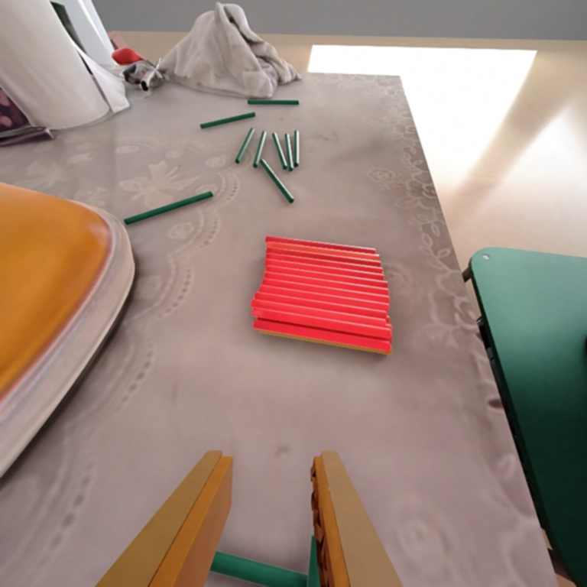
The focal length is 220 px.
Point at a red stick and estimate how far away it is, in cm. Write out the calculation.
Pixel: (330, 322)
Edges: (252, 311), (391, 333)
Size in pixels = sqrt((391 - 252)^2 + (333 - 311)^2) = 141 px
Physical size ≈ 7.5 cm
Depth = focal length * physical size / size in pixels = 220 * 7.5 / 141 = 11.7 cm
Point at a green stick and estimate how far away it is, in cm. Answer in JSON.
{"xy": [148, 214], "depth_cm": 18.5}
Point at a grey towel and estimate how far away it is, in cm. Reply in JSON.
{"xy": [239, 59], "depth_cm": 32.2}
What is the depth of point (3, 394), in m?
0.088
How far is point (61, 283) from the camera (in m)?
0.108
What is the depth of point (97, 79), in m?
0.291
